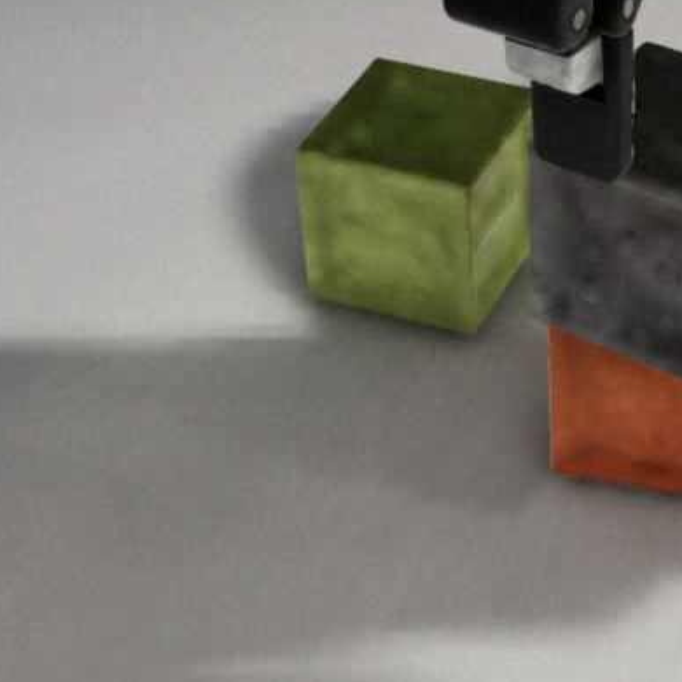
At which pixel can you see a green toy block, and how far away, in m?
[399,215], 0.600 m

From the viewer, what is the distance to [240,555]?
55.2cm

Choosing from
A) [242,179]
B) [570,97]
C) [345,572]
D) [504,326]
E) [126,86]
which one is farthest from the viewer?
[126,86]

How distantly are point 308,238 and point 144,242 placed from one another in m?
0.067

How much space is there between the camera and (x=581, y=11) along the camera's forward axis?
1.327 ft

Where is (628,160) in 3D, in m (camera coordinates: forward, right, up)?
(0.449, 0.061, 0.038)

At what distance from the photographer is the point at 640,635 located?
0.520 m

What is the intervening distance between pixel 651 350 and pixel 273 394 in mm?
130

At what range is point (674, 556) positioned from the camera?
21.24 inches

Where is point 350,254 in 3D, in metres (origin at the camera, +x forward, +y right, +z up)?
(0.618, 0.003, 0.025)

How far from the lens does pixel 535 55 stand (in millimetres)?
425

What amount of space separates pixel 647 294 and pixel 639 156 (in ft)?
0.114

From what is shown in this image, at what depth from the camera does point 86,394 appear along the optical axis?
0.606 metres

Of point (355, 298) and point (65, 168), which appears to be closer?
point (355, 298)

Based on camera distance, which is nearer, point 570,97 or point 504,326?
point 570,97

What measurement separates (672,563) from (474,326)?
0.347 feet

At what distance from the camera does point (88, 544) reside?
55.9 centimetres

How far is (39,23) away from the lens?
0.769m
